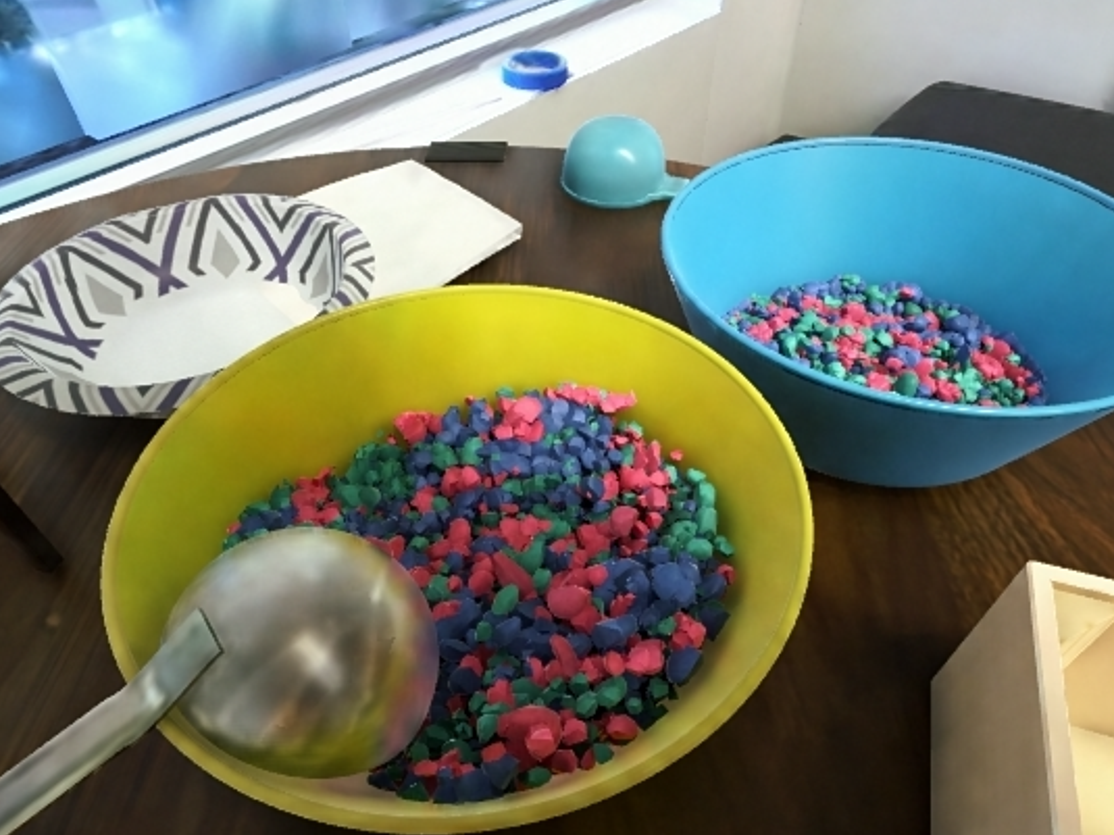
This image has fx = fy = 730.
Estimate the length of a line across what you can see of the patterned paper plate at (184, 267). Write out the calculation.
Real span ≈ 15.7 cm
Edges: (12, 391), (323, 206)
Span in pixels = √((323 − 12)² + (391 − 206)²) = 362 px
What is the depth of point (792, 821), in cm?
19.3
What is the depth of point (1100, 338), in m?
0.264
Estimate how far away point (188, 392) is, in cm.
26.6
